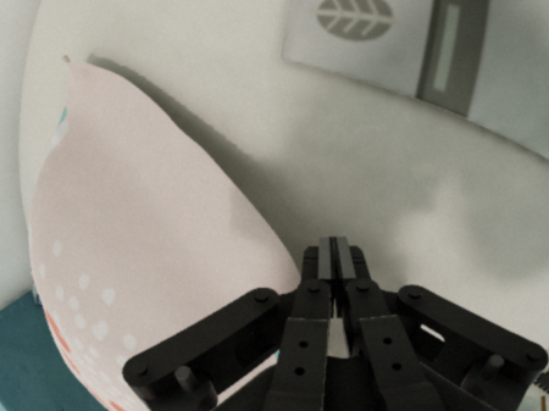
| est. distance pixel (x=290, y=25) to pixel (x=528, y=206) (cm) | 20.4 |
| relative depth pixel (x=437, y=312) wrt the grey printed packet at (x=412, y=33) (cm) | -4.8 |
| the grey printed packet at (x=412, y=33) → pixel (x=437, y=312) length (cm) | 14.6 |
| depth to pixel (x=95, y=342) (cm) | 18.2 |
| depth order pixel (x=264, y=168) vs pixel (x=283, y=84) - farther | pixel (x=264, y=168) |
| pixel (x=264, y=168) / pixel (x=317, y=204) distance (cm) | 4.7 |
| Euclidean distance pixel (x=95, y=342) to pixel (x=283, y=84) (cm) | 25.0 |
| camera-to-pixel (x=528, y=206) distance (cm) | 13.2 |
